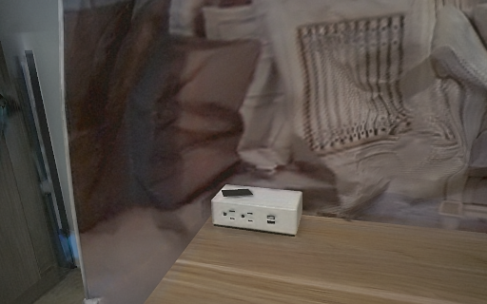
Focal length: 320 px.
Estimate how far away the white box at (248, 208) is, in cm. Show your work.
Physical size ≈ 14.6 cm
Opposite edges: (211, 205), (301, 214)
Size in pixels = sqrt((301 - 211)^2 + (214 - 205)^2) = 90 px
Depth = focal length * physical size / size in pixels = 320 * 14.6 / 90 = 51.9 cm
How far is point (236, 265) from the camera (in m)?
0.437
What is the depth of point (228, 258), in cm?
45.1
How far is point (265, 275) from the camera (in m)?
0.416
